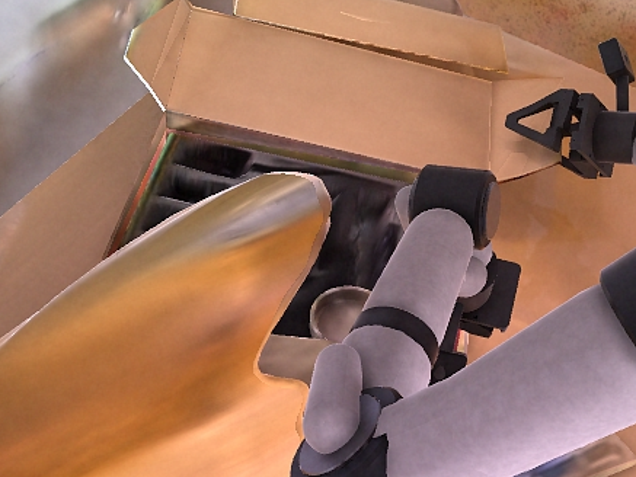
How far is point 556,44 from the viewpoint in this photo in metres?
1.837

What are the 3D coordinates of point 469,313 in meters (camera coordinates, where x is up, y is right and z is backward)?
(-0.068, 0.136, -1.127)

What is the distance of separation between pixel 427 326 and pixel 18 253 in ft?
1.973

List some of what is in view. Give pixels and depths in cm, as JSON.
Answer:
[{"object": "cardboard box", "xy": [316, 119], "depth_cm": 139.8}]

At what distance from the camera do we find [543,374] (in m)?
0.679

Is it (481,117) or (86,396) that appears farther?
(481,117)

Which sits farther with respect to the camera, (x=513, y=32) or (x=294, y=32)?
(x=513, y=32)

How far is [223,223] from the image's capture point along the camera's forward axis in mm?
959

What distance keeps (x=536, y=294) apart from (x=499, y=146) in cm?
17.5

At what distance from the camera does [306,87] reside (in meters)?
1.456

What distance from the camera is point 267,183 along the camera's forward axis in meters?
0.970

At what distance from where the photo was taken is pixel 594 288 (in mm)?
691

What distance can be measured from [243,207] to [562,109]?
0.504 metres

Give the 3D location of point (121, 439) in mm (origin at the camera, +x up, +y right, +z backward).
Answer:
(-151, -147, -952)

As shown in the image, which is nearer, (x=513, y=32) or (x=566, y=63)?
(x=566, y=63)

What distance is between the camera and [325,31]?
1566mm

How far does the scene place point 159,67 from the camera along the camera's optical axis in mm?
1416

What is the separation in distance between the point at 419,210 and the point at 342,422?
26.8 cm
